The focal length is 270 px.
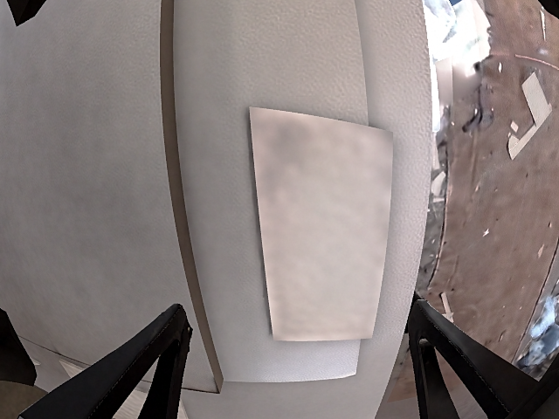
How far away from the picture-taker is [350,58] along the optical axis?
0.397 ft

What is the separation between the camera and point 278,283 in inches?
6.24

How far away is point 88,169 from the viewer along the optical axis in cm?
12.9

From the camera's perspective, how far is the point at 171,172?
13.2 centimetres

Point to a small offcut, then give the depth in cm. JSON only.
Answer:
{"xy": [341, 167], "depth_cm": 13.5}

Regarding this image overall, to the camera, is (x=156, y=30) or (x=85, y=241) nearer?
(x=156, y=30)

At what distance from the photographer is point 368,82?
127mm

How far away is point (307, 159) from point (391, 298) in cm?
11.2

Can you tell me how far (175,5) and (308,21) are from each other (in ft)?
0.249

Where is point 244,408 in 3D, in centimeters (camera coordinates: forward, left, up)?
(21.8, 3.5, -20.1)

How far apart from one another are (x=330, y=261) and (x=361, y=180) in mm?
50

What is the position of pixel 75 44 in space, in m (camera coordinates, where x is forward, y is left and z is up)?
(0.105, 0.120, 0.097)

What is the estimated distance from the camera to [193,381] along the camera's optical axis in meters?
0.180

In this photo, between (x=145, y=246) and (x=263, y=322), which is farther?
(x=263, y=322)

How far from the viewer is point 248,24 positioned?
0.117 meters

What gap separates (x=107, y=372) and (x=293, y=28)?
162mm

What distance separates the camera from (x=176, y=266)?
0.474ft
